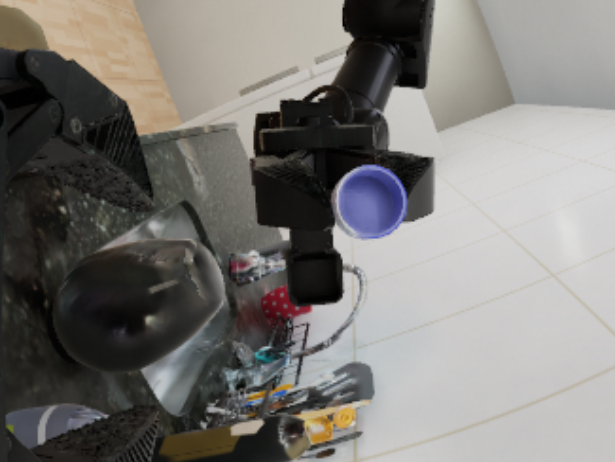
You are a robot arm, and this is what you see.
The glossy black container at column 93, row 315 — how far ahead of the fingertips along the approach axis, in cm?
20.1 centimetres
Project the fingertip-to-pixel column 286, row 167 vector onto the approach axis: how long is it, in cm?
1.8 centimetres
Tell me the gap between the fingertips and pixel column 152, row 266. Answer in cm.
24.3 centimetres
